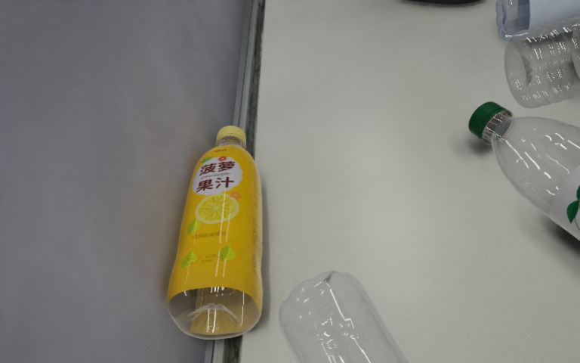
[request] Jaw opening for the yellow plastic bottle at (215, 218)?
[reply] about 6.5 cm
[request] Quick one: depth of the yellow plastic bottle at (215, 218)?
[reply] about 35.2 cm
